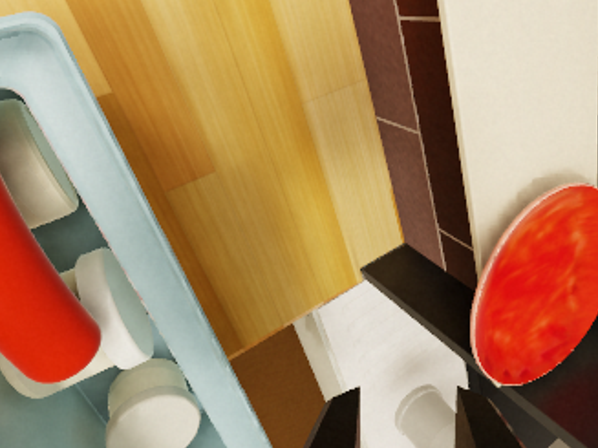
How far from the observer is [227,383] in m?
0.158

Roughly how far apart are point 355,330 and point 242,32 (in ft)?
0.738

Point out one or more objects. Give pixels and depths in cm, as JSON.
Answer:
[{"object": "red plate", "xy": [555, 262], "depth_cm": 19.8}]

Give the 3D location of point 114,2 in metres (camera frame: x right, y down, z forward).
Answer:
(-0.080, -0.101, 0.220)

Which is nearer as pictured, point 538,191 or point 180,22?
point 538,191

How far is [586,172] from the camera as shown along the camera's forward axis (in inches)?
7.41

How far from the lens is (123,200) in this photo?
0.124 metres

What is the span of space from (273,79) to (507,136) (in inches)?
5.57

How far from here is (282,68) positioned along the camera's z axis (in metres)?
0.258

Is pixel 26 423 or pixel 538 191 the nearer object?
pixel 538 191

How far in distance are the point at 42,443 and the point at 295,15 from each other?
235 millimetres

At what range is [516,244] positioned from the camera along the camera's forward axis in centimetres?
18.1

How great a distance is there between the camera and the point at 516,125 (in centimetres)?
16.1

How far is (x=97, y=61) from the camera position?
0.744 feet

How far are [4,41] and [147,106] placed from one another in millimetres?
141

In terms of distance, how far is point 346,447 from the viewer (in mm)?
104

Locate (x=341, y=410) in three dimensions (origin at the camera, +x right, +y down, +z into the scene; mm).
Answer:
(12, 45, 117)

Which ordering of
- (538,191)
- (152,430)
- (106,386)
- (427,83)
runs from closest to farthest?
(538,191) → (427,83) → (152,430) → (106,386)
